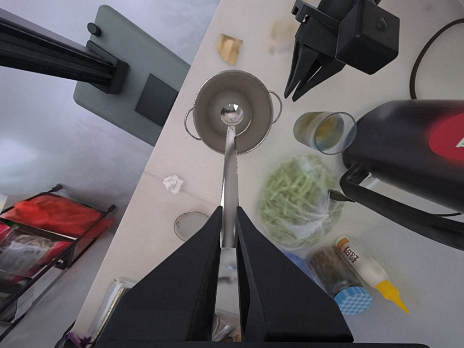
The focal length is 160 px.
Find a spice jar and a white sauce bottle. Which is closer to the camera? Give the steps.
Spice jar: at (328, 263), depth ≈ 41.9 cm
White sauce bottle: at (368, 265), depth ≈ 37.3 cm
Compare the depths: 37.3 < 41.9
Closer: white sauce bottle
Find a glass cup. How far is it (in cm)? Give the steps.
Pixel: (318, 133)
Edges: (324, 111), (324, 154)
Size in pixels = 154 − 111 = 43 px
Actual size ≈ 7.1 cm
Distance from the camera = focal length × actual size ÷ size in pixels = 160 × 7.1 ÷ 43 = 26.4 cm
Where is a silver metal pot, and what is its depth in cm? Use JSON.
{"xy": [251, 133], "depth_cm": 31.1}
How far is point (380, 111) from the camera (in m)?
0.292
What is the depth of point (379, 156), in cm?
27.2
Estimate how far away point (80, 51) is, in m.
0.522
